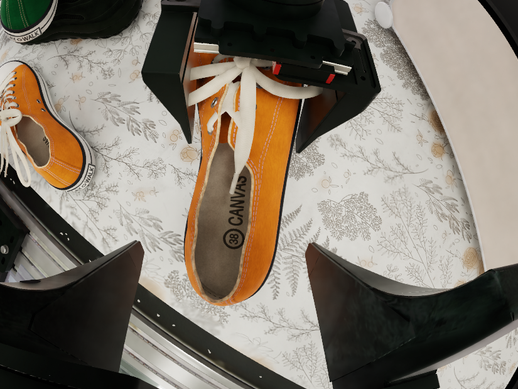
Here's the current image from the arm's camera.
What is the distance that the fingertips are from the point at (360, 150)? ~226 mm
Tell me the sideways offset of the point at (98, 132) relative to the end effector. 157 mm to the left
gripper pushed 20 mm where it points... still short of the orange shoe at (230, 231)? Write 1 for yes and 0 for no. 1
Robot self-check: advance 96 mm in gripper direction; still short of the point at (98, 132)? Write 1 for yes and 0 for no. 1
